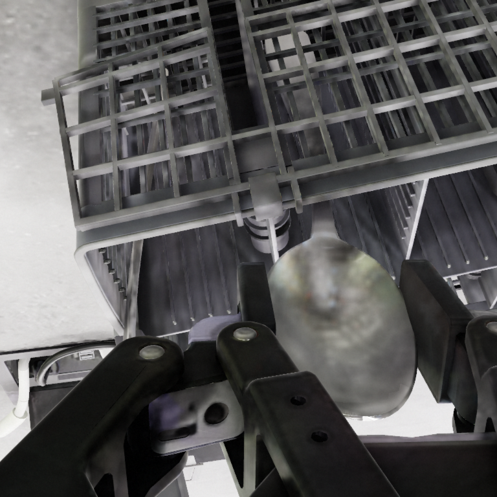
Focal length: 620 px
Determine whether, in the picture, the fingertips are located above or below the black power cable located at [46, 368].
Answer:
The fingertips appear above the black power cable located at [46, 368] in the picture.
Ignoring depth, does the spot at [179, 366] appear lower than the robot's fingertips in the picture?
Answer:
Yes.
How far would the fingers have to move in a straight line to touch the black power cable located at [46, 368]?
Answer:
That's about 40.5 centimetres.
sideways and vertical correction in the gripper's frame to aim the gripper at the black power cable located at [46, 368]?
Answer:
It's 17.7 centimetres left and 21.3 centimetres down in the gripper's frame.
